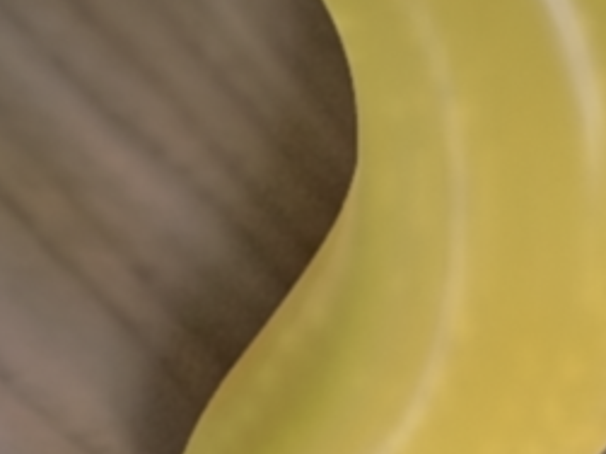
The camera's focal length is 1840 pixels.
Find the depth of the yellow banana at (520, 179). around 13.8 centimeters
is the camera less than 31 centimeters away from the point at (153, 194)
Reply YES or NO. YES
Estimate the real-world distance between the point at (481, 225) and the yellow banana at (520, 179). around 0.7 centimeters
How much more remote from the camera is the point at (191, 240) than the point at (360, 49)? around 6.1 centimeters
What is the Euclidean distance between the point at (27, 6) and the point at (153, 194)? around 2.8 centimeters
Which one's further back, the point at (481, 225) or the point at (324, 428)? the point at (324, 428)
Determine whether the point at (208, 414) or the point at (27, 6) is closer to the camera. the point at (27, 6)
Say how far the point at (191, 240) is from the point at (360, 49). around 6.5 centimeters
